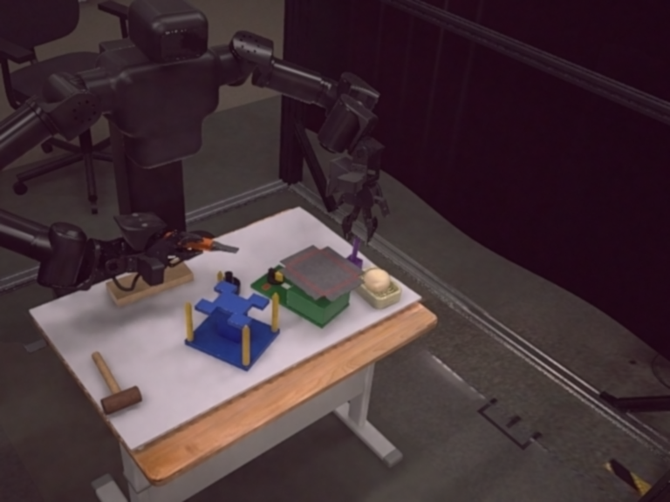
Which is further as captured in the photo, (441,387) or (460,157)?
(460,157)

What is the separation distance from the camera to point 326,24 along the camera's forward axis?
3.394m

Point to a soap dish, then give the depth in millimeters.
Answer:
(364, 293), 1805 millimeters

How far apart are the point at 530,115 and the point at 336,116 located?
1.232m

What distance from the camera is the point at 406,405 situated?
7.659 feet

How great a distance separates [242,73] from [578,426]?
1.522 m

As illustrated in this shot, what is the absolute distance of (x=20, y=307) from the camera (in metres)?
2.566

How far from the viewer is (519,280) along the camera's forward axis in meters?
2.907

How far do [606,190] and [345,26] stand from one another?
146.7 cm

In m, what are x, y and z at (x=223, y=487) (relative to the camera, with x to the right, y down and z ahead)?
(-0.316, 0.672, 2.042)

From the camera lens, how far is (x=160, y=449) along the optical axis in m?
1.441

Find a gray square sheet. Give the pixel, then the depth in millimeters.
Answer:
(306,270), 1708 millimeters

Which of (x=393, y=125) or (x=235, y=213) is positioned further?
(x=393, y=125)

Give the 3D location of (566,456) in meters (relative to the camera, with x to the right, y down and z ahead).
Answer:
(0.715, 0.634, 2.220)

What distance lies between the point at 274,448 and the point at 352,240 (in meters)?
1.110

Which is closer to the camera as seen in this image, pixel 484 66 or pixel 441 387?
pixel 441 387

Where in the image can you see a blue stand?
(223, 331)

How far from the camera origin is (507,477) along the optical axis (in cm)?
214.2

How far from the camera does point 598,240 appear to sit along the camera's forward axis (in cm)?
267.5

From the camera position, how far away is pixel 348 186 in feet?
5.250

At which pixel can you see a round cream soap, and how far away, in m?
(381, 277), 1.798 m

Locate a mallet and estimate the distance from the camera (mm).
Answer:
(129, 398), 1469 mm
